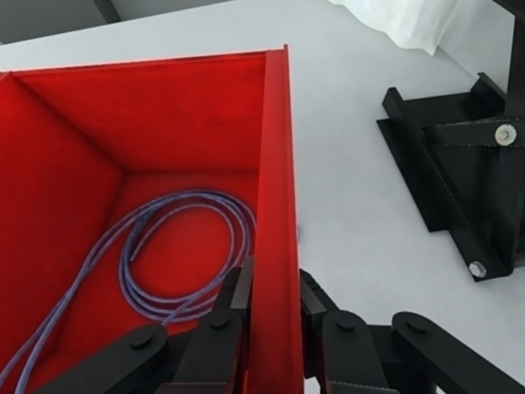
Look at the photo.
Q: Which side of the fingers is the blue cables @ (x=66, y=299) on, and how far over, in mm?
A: left 130 millimetres
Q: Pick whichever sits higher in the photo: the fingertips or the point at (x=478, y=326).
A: the fingertips
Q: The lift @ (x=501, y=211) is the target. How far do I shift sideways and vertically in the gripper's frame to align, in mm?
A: right 314 millimetres / down 30 millimetres
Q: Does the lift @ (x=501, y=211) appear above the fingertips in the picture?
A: yes
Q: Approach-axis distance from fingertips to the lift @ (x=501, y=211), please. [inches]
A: approx. 8.4 inches
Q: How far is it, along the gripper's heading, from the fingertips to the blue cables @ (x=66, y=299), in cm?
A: approx. 4.0 centimetres
